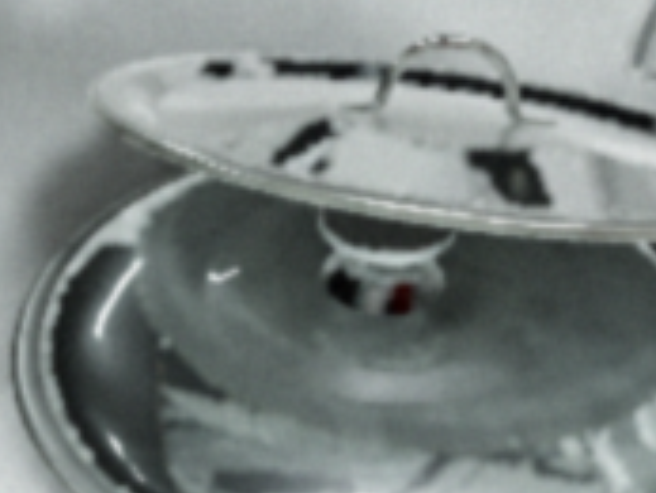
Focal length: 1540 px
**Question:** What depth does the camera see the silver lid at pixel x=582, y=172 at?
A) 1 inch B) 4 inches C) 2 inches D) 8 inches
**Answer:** D) 8 inches

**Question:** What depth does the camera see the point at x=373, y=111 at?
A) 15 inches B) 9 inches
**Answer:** B) 9 inches

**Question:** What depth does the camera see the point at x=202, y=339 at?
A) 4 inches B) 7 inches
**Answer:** B) 7 inches

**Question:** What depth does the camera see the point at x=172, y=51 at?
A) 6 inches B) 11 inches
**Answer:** B) 11 inches

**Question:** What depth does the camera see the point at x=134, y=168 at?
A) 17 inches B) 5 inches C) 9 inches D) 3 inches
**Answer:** C) 9 inches

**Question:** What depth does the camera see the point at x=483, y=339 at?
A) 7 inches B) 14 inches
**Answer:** A) 7 inches

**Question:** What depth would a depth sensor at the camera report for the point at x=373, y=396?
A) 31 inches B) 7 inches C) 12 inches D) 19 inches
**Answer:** B) 7 inches

